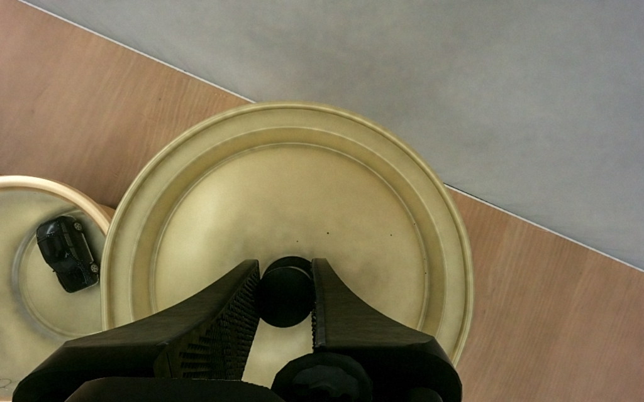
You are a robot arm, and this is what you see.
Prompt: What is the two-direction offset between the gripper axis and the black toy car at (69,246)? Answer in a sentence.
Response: Move the gripper 20 cm to the left and 5 cm down.

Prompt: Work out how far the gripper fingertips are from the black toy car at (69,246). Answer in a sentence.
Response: Distance is 24 cm.

